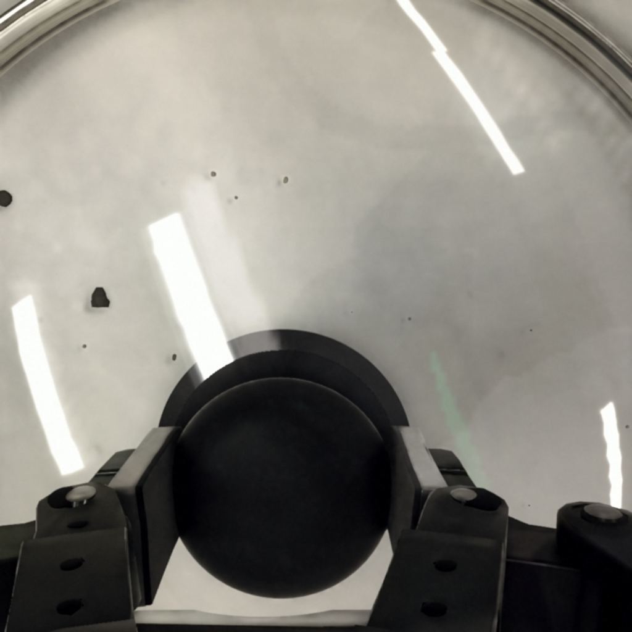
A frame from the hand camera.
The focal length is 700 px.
Camera distance of the spot at pixel 288,485? Give it in centimeters.
13.4 centimetres
Judging from the image, how far is the spot at pixel 409,481 from the spot at pixel 448,545? Give it in centimeters.
3.8 centimetres
Depth-wise, which is further back, the spot at pixel 448,545 or the spot at pixel 409,481?
the spot at pixel 409,481
how far away is the spot at pixel 573,17 from the camera in this shot
Give it in centimeters.
16.6 centimetres
In terms of depth, which comes first from the camera: the spot at pixel 92,511 or the spot at pixel 199,439?
the spot at pixel 92,511
Depth to the spot at pixel 367,483, please. Give it in centimeters.
13.7 centimetres
Measure the straight-line distance from the spot at pixel 573,17 to the spot at pixel 199,439. Give it in centimeters.
12.9 centimetres
